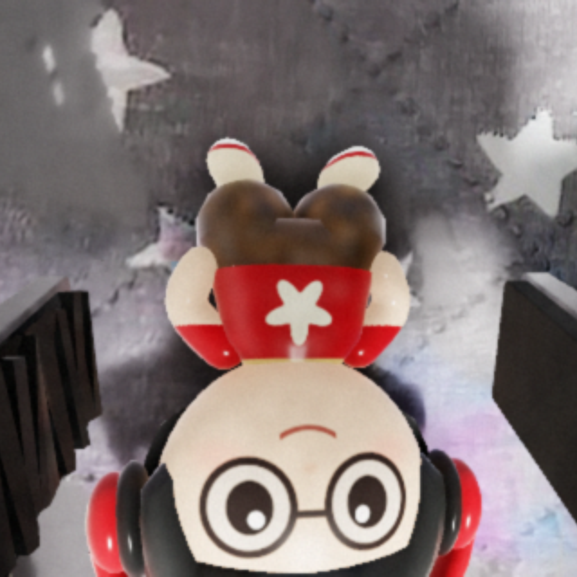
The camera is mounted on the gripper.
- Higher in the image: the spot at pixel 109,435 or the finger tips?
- the finger tips
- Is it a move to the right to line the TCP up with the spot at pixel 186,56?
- no
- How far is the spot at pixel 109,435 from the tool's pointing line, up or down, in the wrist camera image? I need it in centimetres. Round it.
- down 4 cm
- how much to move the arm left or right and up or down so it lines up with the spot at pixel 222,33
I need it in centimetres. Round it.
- left 1 cm; up 5 cm
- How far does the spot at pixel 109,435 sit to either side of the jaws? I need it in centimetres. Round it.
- left 4 cm
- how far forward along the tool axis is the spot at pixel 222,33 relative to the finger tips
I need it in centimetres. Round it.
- roughly 6 cm
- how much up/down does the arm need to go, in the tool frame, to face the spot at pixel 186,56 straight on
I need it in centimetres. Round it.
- up 4 cm
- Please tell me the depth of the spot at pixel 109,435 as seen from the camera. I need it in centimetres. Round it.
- roughly 13 cm
